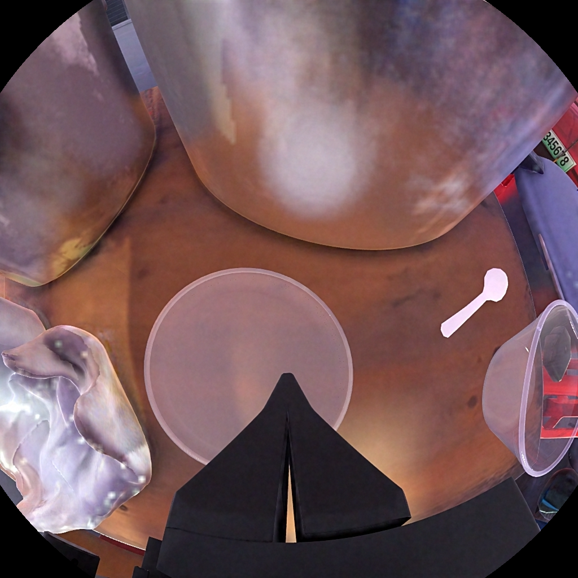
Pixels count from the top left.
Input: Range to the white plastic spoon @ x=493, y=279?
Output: It's about 16.8 centimetres away.
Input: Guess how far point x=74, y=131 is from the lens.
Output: Its depth is about 9.3 centimetres.
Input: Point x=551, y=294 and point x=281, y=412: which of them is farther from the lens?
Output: Point x=551, y=294 is deeper.
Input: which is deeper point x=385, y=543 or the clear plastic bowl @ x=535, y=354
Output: The clear plastic bowl @ x=535, y=354 is the more distant one.
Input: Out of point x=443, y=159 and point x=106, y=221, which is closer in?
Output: Point x=443, y=159 is in front.
